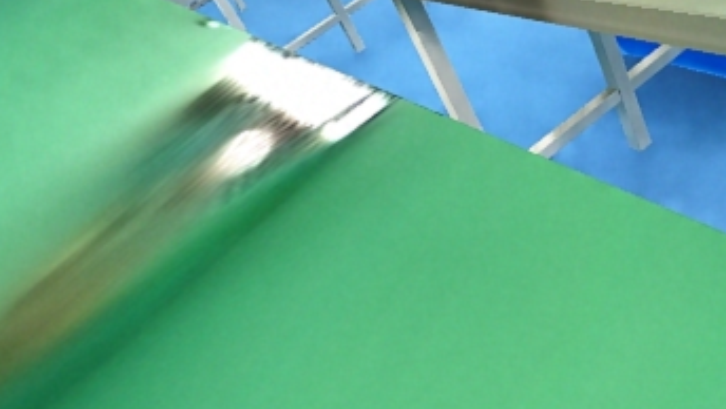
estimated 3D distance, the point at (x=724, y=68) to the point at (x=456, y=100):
0.71 metres.
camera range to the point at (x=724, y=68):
1.70 metres.
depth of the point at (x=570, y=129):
1.57 metres.
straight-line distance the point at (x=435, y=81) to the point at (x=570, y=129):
0.34 metres.
